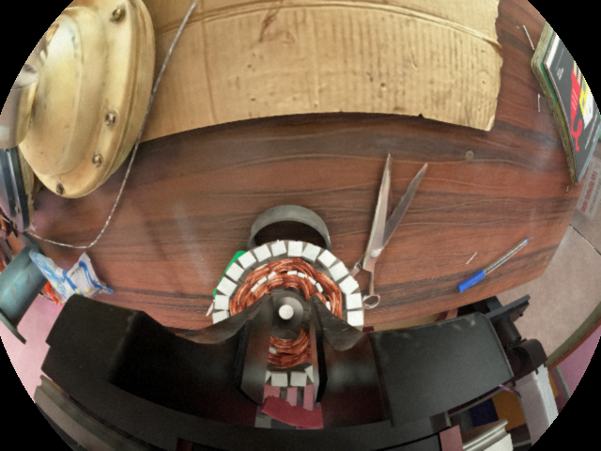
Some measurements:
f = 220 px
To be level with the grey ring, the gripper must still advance 62 millimeters.
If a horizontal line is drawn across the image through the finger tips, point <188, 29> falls above it.
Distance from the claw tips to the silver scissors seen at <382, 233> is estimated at 105 millimeters.
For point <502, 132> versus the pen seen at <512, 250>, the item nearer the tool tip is point <502, 132>.
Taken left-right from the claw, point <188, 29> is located 71 millimeters to the left.
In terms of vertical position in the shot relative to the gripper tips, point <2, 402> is further down.
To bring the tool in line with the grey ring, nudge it left.
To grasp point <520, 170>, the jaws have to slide right.
